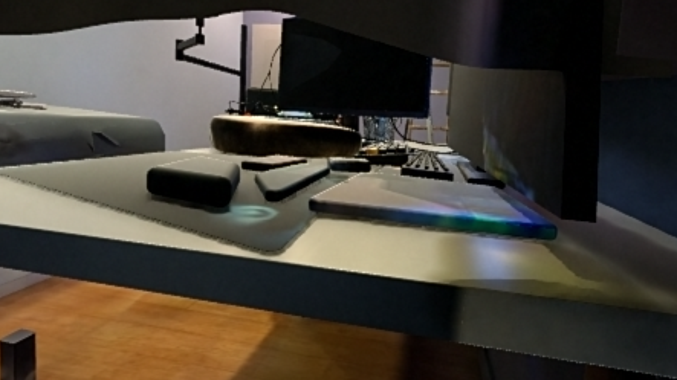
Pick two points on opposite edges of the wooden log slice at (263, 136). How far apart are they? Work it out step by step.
Physical size ≈ 33.8 cm
Endpoints: (209, 132), (361, 144)
Apparent size = √((361 − 209)² + (144 − 132)²) = 152 px
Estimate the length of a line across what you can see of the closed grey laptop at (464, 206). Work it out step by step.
Physical size ≈ 19.5 cm
Endpoints: (327, 190), (540, 215)
Apparent size = √((540 − 327)² + (215 − 190)²) = 214 px
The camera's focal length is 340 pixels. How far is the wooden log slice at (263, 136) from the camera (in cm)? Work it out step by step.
Depth = focal length × physical size ÷ apparent size = 340 × 33.8 ÷ 152 = 75.6 cm
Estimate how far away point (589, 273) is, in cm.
20.9
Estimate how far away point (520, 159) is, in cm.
30.0
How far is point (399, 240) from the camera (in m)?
0.25
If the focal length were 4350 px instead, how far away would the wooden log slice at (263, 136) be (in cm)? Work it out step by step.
Depth = focal length × physical size ÷ apparent size = 4350 × 33.8 ÷ 152 = 967.3 cm
